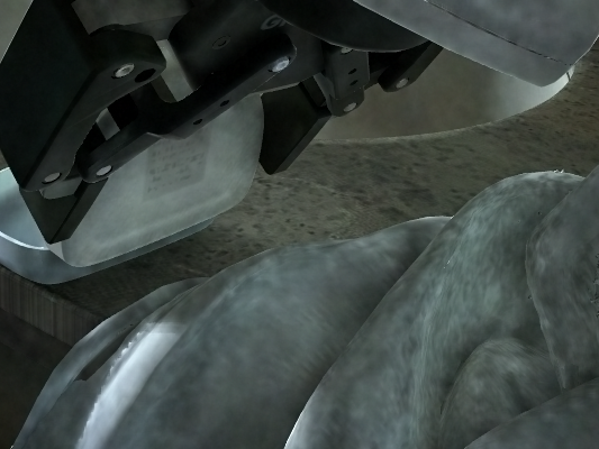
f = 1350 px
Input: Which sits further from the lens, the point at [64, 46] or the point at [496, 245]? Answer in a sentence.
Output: The point at [496, 245] sits farther back.
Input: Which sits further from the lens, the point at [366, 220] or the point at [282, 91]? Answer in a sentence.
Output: The point at [366, 220] sits farther back.
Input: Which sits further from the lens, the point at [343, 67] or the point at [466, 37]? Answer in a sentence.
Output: The point at [343, 67] sits farther back.
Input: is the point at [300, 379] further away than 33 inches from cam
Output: no
